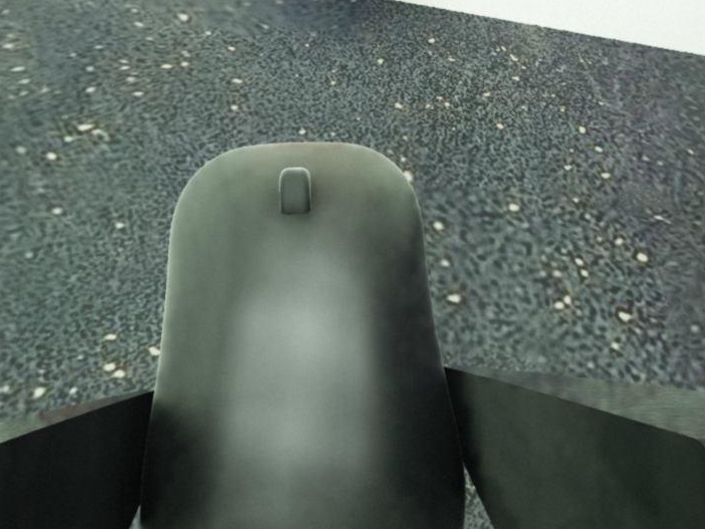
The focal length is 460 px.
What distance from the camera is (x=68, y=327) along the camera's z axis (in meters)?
0.26

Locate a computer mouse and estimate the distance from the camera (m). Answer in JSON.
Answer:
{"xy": [297, 376], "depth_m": 0.084}

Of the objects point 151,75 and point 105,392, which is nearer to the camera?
point 105,392

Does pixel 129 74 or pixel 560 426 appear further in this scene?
pixel 129 74

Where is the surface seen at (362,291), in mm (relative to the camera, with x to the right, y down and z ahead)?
(2, 5, 93)

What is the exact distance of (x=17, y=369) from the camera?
9.80 inches

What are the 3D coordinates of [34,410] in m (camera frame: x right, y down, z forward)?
(-0.162, 0.075, 0.241)

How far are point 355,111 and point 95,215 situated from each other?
18.3 cm

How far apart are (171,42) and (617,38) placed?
365mm

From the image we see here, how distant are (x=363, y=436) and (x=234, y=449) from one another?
0.02m

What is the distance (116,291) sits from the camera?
268 mm

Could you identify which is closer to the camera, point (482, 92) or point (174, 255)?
point (174, 255)

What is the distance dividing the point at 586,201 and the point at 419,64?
158 mm

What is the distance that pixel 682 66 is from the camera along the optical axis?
36.4cm

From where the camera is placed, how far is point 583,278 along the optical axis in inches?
11.22

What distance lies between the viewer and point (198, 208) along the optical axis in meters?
0.11

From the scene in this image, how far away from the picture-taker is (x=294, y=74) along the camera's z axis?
34.1 cm

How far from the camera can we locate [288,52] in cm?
34.9
